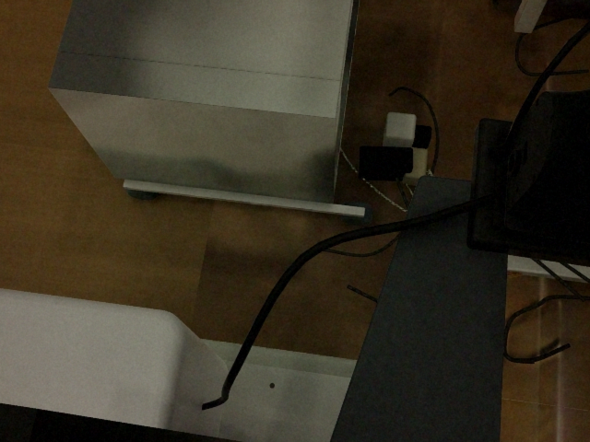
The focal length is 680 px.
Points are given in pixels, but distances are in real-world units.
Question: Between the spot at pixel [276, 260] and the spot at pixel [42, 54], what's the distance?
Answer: 0.75 meters

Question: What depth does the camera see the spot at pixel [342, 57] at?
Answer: Roughly 1.06 meters.

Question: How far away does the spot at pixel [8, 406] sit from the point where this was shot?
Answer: Estimated at 0.18 meters.

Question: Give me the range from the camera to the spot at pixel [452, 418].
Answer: Looks like 0.43 meters.

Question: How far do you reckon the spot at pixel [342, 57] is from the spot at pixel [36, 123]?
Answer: ~0.81 meters

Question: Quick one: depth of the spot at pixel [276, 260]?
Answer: Its depth is about 1.40 meters.

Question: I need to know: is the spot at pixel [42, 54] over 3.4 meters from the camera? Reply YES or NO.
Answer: NO

